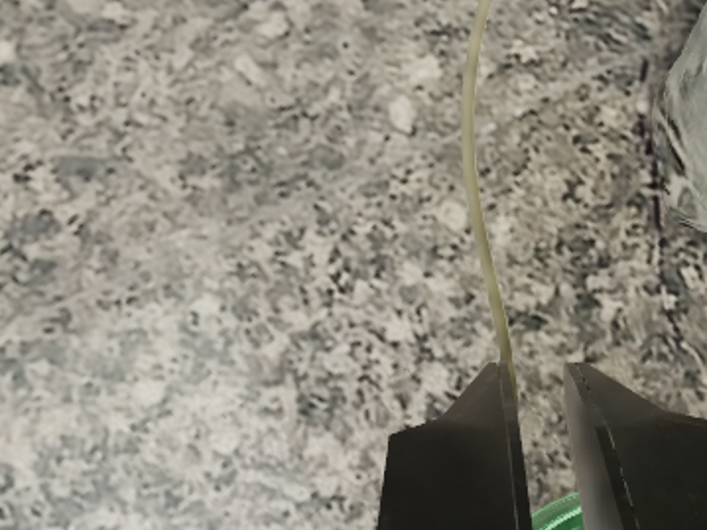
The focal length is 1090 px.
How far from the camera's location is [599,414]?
0.348 ft

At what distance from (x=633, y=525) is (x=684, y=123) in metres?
0.284

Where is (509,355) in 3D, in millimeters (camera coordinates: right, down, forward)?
(19, 11, 135)

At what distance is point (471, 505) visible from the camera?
0.292ft

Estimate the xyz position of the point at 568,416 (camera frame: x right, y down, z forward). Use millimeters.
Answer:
(26, 19, 132)

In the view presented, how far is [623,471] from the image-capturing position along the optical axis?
92 millimetres

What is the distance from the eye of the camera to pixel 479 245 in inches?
5.42

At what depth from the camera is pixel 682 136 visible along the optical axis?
1.137 ft

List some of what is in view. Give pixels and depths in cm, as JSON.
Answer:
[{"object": "thin pale strand", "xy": [489, 268], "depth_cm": 13.7}]

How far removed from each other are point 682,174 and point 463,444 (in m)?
0.274

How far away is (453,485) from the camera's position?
0.303 feet

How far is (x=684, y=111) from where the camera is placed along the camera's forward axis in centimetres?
34.7

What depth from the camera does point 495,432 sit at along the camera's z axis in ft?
0.333
